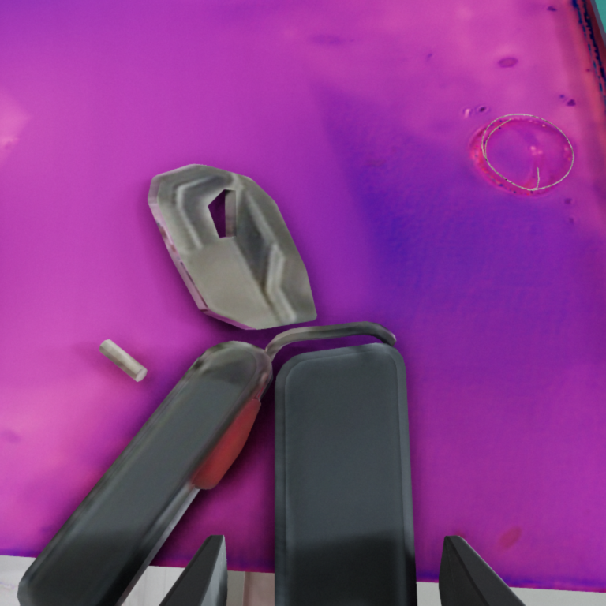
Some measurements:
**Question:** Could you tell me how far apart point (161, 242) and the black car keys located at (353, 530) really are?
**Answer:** 3.6 inches.

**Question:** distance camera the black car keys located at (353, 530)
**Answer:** 4.5 inches.

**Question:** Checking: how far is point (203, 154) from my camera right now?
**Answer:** 6.6 inches.

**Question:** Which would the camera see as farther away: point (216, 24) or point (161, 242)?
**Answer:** Point (216, 24).

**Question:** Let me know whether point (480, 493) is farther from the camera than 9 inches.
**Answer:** No.

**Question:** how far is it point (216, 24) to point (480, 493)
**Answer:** 6.4 inches.

